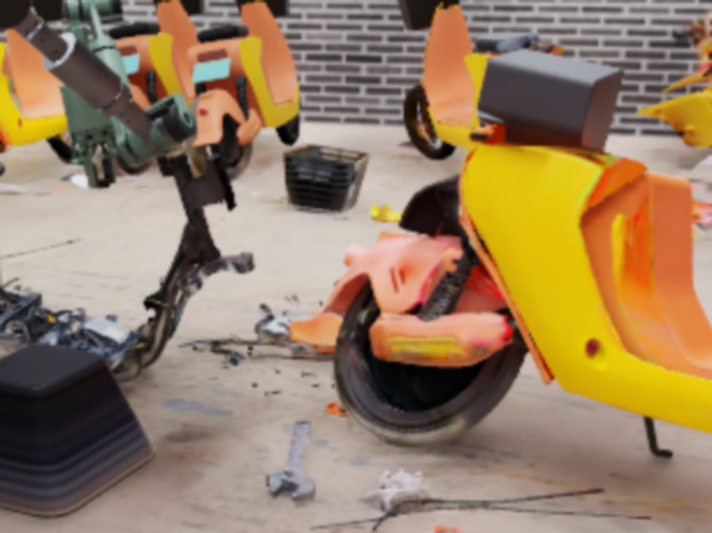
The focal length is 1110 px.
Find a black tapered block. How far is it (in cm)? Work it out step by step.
Pixel: (38, 413)
Opposite edges: (44, 518), (77, 350)
Span in the image = √((77 − 44)² + (518 − 350)²) = 171 px
Real span ≈ 32.5 cm
Distance = focal length × real span ÷ span in the image = 1110 × 32.5 ÷ 171 = 211.0 cm
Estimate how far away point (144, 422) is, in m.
2.354
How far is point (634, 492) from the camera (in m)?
2.055
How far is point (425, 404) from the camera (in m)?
2.226
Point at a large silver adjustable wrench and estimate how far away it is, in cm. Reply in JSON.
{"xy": [288, 476], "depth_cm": 206.7}
